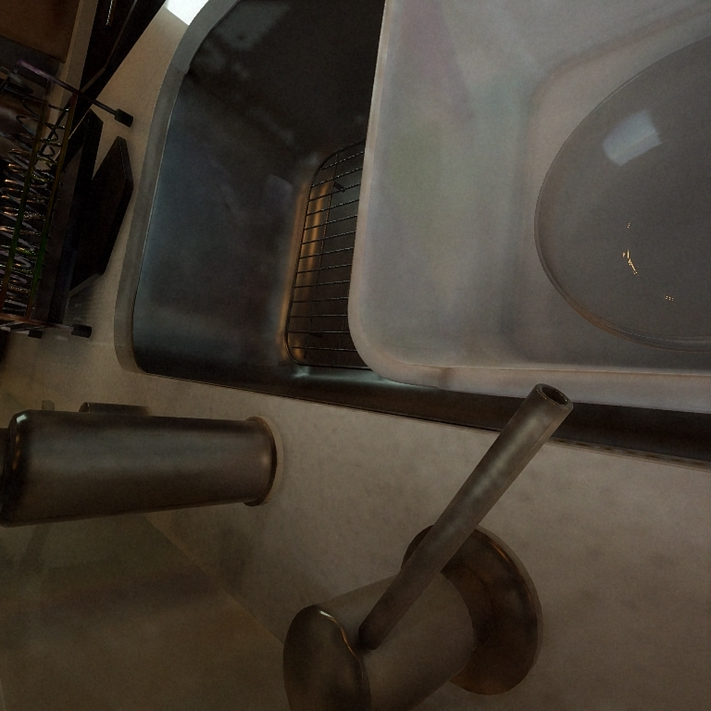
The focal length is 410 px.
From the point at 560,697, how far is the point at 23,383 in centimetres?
104.9

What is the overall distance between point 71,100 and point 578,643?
728 mm

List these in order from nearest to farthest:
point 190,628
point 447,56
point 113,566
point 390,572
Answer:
1. point 390,572
2. point 190,628
3. point 113,566
4. point 447,56

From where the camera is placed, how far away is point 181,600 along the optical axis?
22.9 cm

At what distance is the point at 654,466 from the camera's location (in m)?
0.12

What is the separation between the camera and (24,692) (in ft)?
0.51

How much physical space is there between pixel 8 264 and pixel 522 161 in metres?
0.59

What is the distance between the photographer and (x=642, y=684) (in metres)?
0.11

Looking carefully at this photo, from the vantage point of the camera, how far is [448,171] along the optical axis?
1.061ft

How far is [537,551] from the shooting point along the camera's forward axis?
5.19 inches

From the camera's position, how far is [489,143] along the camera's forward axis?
0.36 meters

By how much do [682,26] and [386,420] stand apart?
0.41 m

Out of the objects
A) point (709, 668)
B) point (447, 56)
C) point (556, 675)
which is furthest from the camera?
point (447, 56)

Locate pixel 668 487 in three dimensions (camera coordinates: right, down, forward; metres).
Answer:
(0.086, 0.036, 0.112)

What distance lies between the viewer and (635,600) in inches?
4.45

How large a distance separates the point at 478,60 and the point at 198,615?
0.46 meters

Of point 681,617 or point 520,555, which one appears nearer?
point 681,617

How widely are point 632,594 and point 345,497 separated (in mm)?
113

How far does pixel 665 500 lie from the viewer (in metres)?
0.11

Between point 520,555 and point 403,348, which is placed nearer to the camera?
point 520,555

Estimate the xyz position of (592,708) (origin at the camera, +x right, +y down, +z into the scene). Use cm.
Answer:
(6.7, 10.0, 11.6)

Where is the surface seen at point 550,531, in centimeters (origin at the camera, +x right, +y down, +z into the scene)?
(6.2, 5.6, 13.0)
